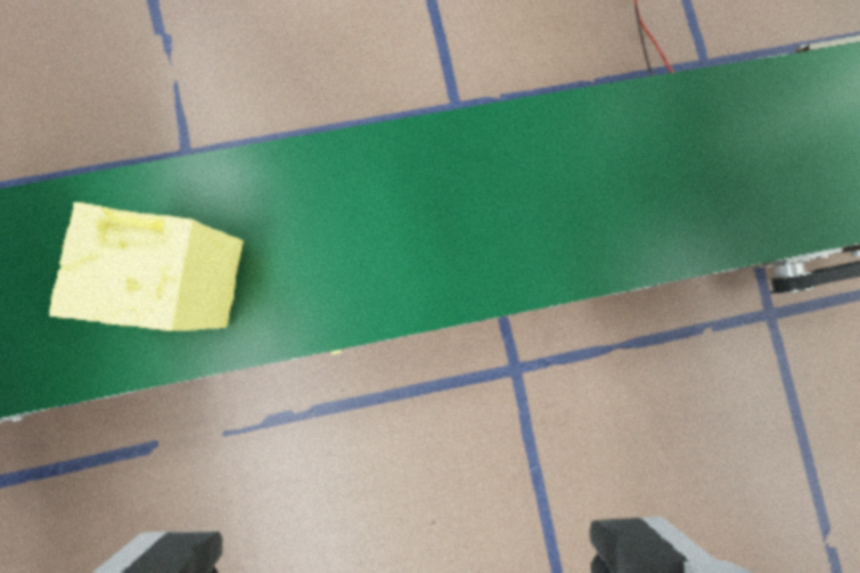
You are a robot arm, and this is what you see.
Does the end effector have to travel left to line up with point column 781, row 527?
no
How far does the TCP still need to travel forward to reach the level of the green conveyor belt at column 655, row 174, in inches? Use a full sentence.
Projected onto the approach axis, the distance from the fingertips to the green conveyor belt at column 655, row 174 comes to 6.8 inches.
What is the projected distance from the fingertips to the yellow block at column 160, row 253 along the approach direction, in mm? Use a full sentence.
Counting only the direction the gripper points, the yellow block at column 160, row 253 is ahead of the jaw tips by 116 millimeters.
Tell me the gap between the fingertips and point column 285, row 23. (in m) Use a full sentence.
Distance from the claw tips to point column 285, row 23 is estimated at 0.414 meters.
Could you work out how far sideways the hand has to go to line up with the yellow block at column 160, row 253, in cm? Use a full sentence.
The horizontal offset in the image from the tool tip to the yellow block at column 160, row 253 is 12.9 centimeters to the left.
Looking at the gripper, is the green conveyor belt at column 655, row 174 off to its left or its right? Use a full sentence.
The lateral correction needed for the green conveyor belt at column 655, row 174 is to the right.
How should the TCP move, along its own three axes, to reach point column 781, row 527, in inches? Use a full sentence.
Using the gripper's own axes, the move from the fingertips to point column 781, row 527 is 12.6 inches to the right, 5.2 inches down and 9.4 inches forward.
